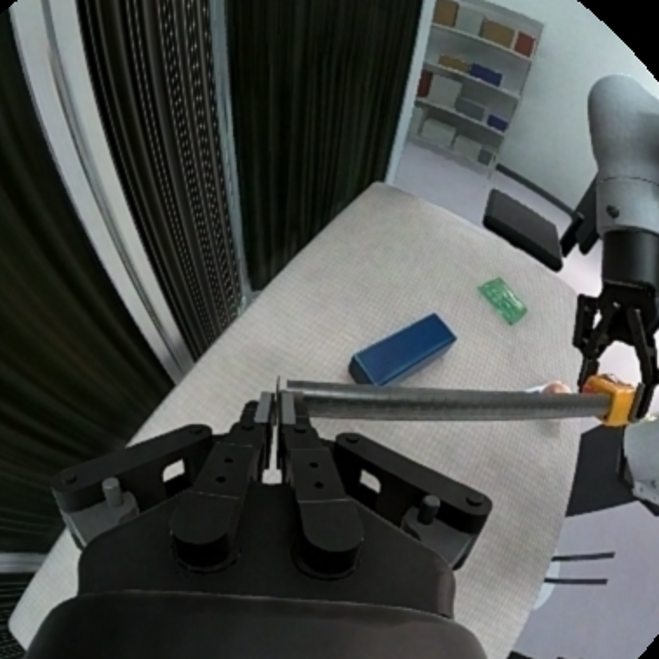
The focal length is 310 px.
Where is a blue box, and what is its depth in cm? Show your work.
Pixel: (428, 334)
Endpoints: (391, 333), (413, 375)
Apparent size = √((413 - 391)² + (375 - 333)²) = 47 px
Real size ≈ 6.3 cm
Depth = focal length · real size / apparent size = 310 · 6.3 / 47 = 41.6 cm
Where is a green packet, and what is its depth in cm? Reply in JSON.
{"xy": [513, 310], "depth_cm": 48.8}
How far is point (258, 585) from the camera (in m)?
0.05
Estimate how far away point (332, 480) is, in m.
0.07
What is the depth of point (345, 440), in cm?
10.6
